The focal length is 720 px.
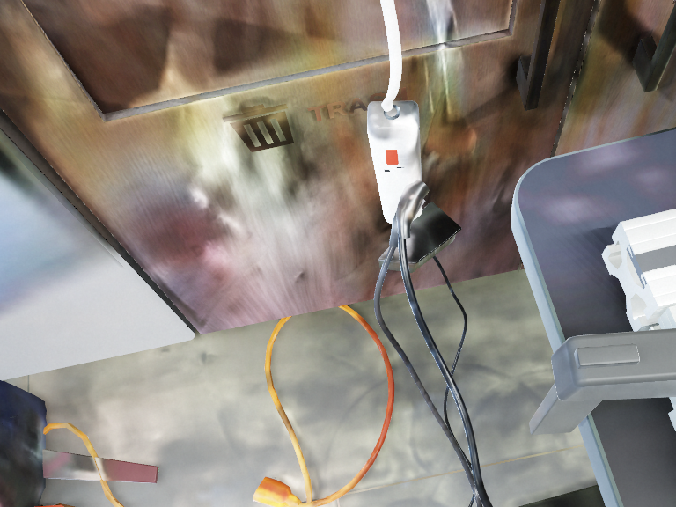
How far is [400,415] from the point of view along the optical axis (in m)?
1.07

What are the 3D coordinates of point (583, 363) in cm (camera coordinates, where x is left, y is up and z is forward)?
(-7.3, -3.3, 21.6)

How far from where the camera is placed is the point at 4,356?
3.164ft

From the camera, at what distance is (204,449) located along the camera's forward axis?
107.8 centimetres

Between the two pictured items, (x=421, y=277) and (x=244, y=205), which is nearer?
(x=244, y=205)

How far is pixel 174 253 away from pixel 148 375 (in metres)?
0.40

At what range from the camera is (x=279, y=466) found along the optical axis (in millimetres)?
1056

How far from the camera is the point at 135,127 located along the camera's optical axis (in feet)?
1.97

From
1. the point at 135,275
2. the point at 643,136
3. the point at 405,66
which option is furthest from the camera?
the point at 135,275

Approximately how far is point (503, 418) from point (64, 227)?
0.67 meters

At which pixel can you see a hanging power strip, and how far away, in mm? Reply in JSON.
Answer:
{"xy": [391, 140], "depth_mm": 569}

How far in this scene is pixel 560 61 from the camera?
2.031 feet

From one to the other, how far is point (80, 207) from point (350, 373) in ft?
1.76

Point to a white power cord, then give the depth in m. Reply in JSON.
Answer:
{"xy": [398, 64], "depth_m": 0.502}

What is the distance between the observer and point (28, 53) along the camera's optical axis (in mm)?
506

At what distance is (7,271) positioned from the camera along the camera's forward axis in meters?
0.76

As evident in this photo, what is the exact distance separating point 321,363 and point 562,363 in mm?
900

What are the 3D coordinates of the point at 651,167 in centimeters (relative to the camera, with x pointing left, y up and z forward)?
(-14.6, 4.0, 33.5)

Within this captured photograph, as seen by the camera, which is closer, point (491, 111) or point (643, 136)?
point (643, 136)
